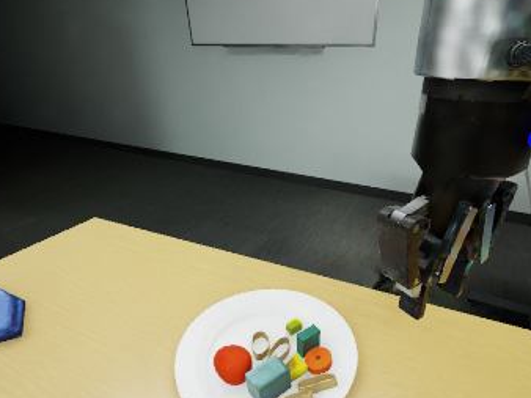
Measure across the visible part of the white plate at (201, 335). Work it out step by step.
Real size ≈ 21.7 cm
Opposite edges: (174, 365), (356, 365)
Apparent size = 356 - 174 = 182 px
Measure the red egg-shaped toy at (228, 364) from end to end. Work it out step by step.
Real size ≈ 4.6 cm
Opposite edges: (213, 364), (252, 364)
Apparent size = 252 - 213 = 39 px
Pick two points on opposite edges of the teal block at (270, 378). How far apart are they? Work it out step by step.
Real size ≈ 5.2 cm
Opposite edges: (249, 394), (287, 366)
Apparent size = √((287 - 249)² + (394 - 366)²) = 47 px
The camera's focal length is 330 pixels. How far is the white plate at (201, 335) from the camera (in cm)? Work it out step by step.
Distance = focal length · real size / apparent size = 330 · 21.7 / 182 = 39.3 cm
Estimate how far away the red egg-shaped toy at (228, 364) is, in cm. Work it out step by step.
Distance = focal length · real size / apparent size = 330 · 4.6 / 39 = 38.9 cm
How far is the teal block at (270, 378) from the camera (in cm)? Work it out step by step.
Distance = focal length · real size / apparent size = 330 · 5.2 / 47 = 36.5 cm
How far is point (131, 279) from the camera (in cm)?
56.5
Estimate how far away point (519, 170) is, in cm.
20.4
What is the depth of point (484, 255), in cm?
26.8
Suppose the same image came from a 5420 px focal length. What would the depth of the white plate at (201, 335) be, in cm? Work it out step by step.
Distance = focal length · real size / apparent size = 5420 · 21.7 / 182 = 646.2 cm
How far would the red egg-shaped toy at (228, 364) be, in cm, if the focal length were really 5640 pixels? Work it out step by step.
Distance = focal length · real size / apparent size = 5640 · 4.6 / 39 = 665.2 cm
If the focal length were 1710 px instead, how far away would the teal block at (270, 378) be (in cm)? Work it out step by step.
Distance = focal length · real size / apparent size = 1710 · 5.2 / 47 = 189.2 cm
